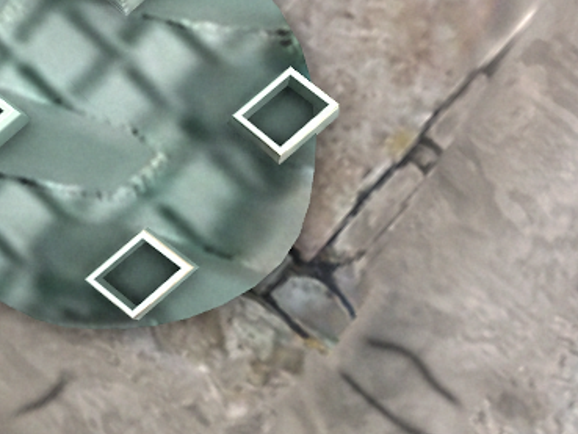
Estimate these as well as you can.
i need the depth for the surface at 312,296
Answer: ~0.61 m
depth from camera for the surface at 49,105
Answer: ~0.59 m
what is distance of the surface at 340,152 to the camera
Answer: ~0.61 m
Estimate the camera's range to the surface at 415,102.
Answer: ~0.61 m
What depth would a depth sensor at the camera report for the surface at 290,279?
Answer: ~0.61 m
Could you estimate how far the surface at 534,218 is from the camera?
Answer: ~0.61 m
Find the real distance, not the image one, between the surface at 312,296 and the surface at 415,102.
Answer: ~0.13 m
